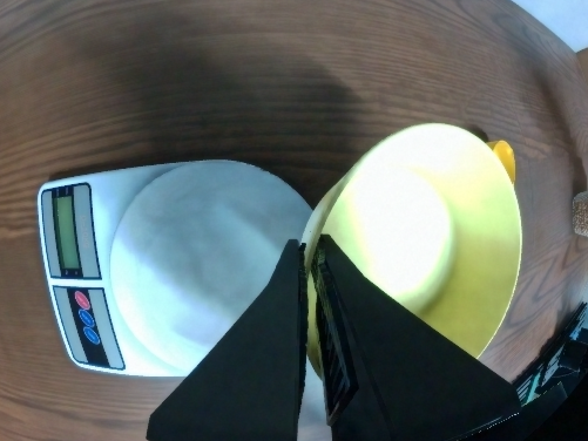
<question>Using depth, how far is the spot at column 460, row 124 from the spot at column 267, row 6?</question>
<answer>Around 234 mm.</answer>
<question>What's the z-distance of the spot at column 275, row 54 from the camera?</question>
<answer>Around 192 mm.</answer>
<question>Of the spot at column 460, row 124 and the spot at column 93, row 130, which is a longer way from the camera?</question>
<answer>The spot at column 460, row 124.</answer>
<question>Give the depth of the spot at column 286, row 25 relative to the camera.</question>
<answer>Around 193 mm.</answer>
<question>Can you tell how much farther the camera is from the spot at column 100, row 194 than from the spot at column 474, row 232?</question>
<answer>Around 20 mm.</answer>
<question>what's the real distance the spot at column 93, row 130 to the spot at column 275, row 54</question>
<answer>Around 162 mm.</answer>
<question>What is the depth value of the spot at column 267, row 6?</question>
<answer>Around 187 mm.</answer>
